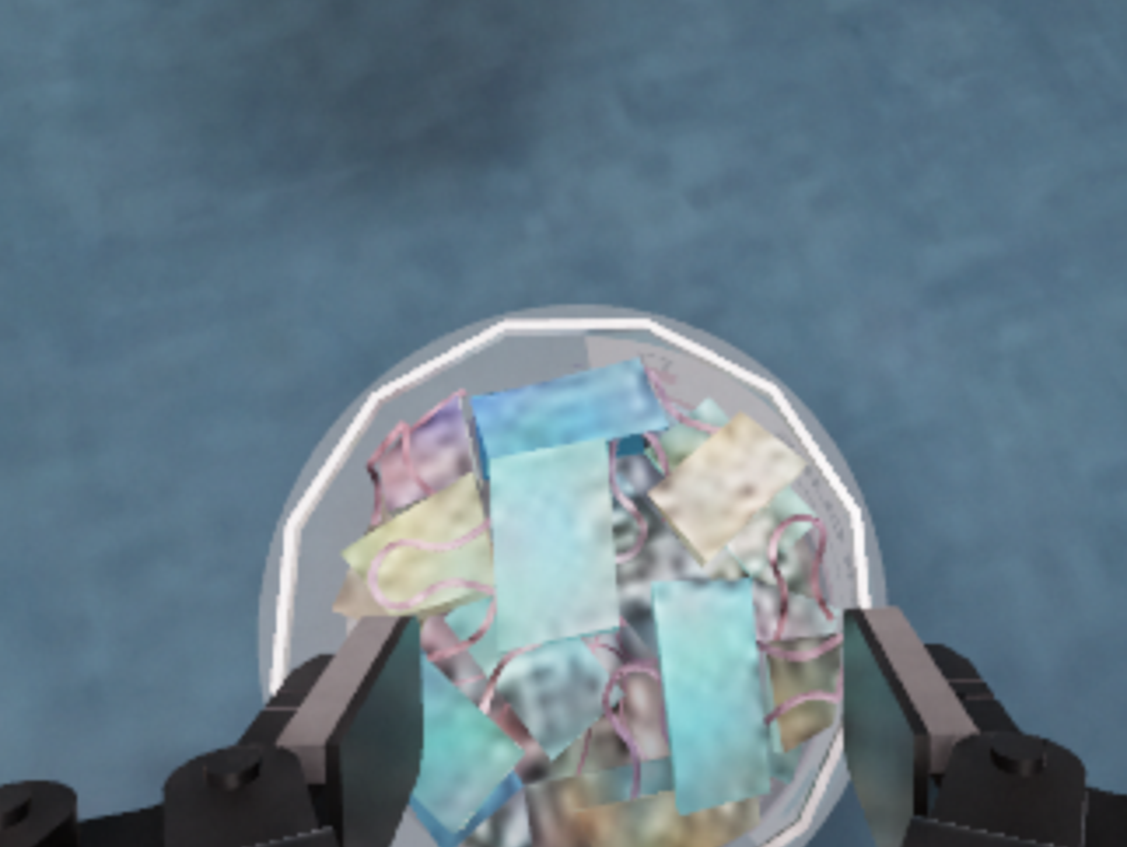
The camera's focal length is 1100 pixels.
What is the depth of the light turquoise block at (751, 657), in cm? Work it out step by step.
True span ~ 3.2 cm
Opposite edges: (742, 577), (767, 793)
Apparent span = sqrt((767 - 742)**2 + (793 - 577)**2) = 217 px
Depth = focal length * true span / apparent span = 1100 * 3.2 / 217 = 16.2 cm
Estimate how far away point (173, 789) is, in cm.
10.0
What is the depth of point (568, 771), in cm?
18.6
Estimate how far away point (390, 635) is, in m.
0.137
